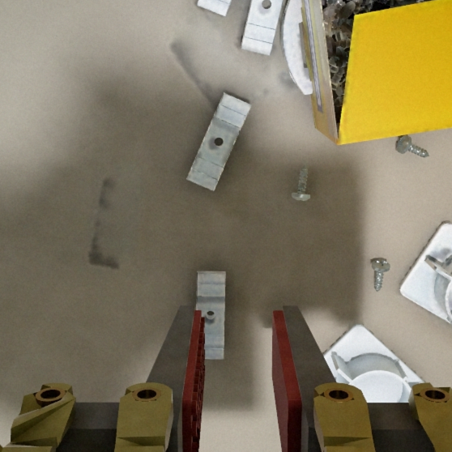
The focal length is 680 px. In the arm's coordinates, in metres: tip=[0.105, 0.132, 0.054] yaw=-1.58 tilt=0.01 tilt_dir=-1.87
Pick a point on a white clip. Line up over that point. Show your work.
White clip: at (257, 32)
Where the gripper would land: (236, 308)
Error right in the image ≈ 0.005 m
Error up in the image ≈ 0.092 m
Image right, in the arm's axes = (cos(yaw), sin(yaw)) = (cos(-1.58), sin(-1.58)) = (-0.009, -1.000)
Image up, in the arm's axes = (-sin(yaw), cos(yaw)) = (1.000, -0.009)
Move = error right * image right + error up * image up = 0.005 * (-0.009, -1.000) + 0.092 * (1.000, -0.009) = (0.092, -0.006) m
Goal = tip + move = (0.105, 0.132) + (0.092, -0.006) = (0.197, 0.126) m
Distance to move = sqrt(0.092^2 + (-0.006)^2) = 0.092 m
Lined up already (within 0.02 m)? 0.092 >= 0.02, so no
